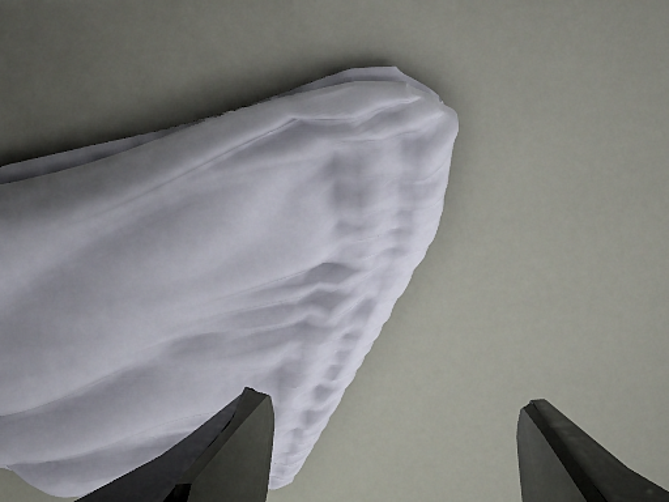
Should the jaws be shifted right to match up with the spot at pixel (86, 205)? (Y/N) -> N
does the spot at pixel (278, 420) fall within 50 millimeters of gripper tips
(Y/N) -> N
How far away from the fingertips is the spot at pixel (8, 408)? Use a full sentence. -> Distance from the claw tips to the spot at pixel (8, 408) is estimated at 136 millimeters.
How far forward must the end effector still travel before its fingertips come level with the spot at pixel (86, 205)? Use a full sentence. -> Looking down the gripper's axis, the fingertips are behind the spot at pixel (86, 205) by 46 millimeters.
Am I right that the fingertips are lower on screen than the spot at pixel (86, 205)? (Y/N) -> Y.
